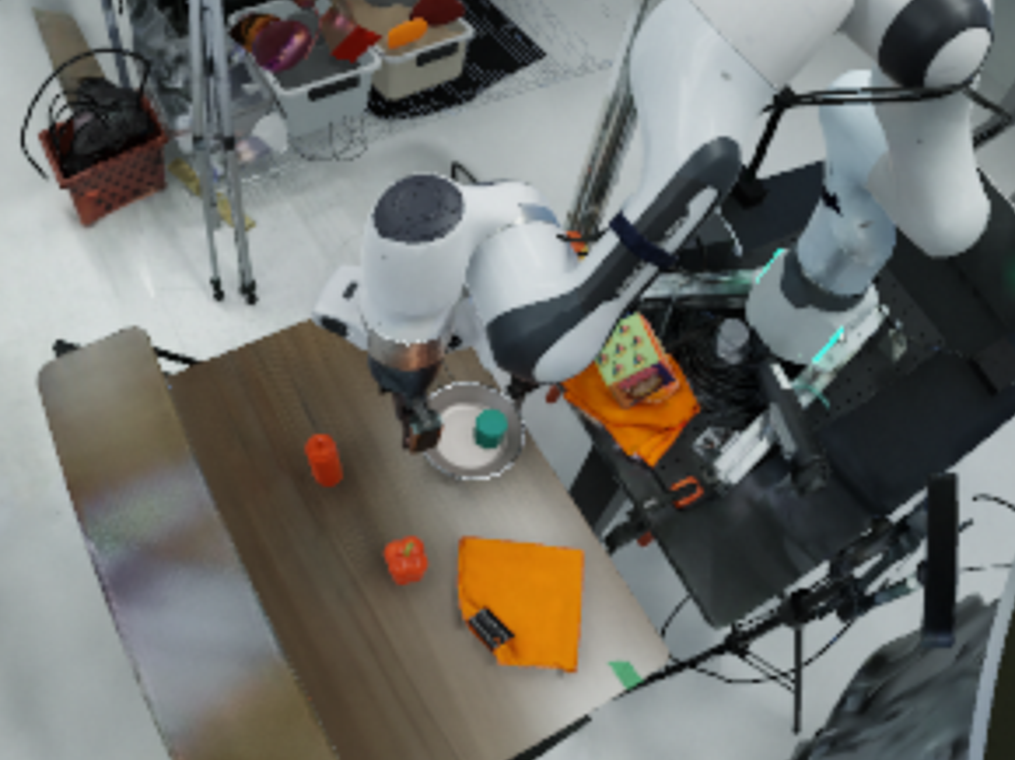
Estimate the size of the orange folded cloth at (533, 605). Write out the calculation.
Physical span ~ 14.3 cm
Edges: (458, 597), (580, 610)
Span in pixels = sqrt((580 - 458)**2 + (610 - 597)**2) = 123 px
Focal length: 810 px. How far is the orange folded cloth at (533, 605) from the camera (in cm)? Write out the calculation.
Distance from the camera = focal length * physical span / span in pixels = 810 * 14.3 / 123 = 94.2 cm
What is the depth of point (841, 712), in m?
1.018
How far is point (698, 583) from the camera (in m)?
0.950
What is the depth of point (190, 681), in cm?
70.9
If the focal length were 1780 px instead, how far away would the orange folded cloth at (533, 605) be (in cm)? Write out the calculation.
Distance from the camera = focal length * physical span / span in pixels = 1780 * 14.3 / 123 = 206.9 cm
